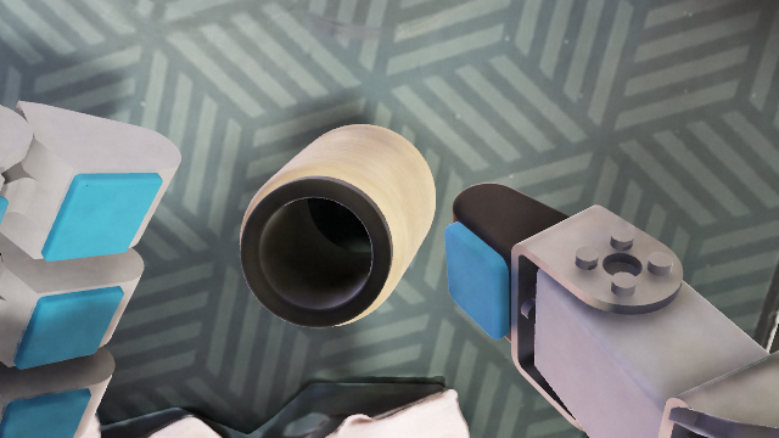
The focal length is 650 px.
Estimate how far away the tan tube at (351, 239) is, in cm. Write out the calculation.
Actual span: about 3.5 cm
Opposite edges: (281, 169), (396, 284)
Span in pixels = sqrt((396 - 281)^2 + (284 - 169)^2) = 163 px
Distance from the camera = focal length * actual span / span in pixels = 650 * 3.5 / 163 = 14.0 cm
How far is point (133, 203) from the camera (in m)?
0.133
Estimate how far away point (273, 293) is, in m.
0.133
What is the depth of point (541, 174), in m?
0.233
